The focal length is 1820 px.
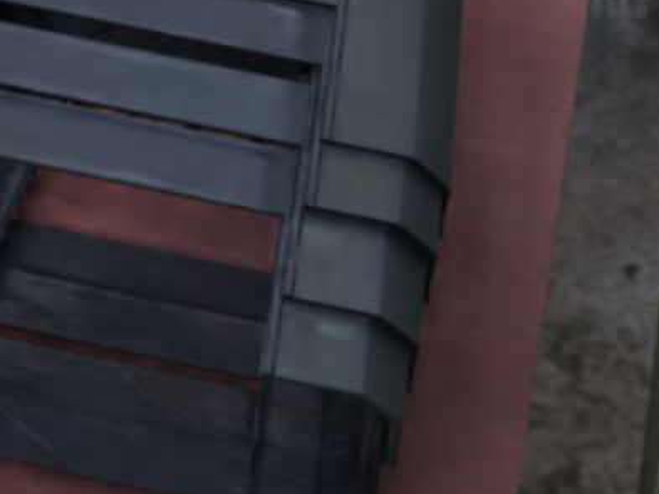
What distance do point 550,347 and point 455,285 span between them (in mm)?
828

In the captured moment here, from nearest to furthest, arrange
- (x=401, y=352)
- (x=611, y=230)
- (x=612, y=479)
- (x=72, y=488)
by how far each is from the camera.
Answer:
1. (x=401, y=352)
2. (x=72, y=488)
3. (x=612, y=479)
4. (x=611, y=230)

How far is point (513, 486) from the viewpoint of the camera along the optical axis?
115.6 cm

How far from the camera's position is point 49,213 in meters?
1.231

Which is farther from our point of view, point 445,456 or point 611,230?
point 611,230

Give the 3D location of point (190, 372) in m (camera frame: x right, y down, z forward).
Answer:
(-0.090, 0.081, 1.182)

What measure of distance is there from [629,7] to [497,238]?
1076 mm

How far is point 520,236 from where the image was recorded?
1239 mm

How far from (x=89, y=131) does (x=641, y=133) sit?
1377 mm

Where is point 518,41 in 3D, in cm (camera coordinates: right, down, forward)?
(13.6, -14.9, 131.4)

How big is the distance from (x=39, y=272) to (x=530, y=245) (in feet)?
1.083

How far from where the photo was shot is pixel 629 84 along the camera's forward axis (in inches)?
86.24

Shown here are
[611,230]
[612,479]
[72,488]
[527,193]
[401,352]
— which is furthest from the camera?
[611,230]

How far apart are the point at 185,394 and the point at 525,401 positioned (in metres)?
0.220

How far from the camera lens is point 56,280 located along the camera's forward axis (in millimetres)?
1201

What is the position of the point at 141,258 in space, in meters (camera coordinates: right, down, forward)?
(-0.125, 0.008, 1.215)

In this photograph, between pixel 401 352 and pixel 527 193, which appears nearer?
pixel 401 352

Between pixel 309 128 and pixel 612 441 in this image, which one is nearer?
pixel 309 128

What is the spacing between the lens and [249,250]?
1225 mm

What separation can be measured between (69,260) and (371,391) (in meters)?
0.457

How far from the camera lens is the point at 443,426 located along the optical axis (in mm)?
1173

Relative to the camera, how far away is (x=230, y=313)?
3.937 ft

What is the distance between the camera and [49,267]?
120.9 centimetres
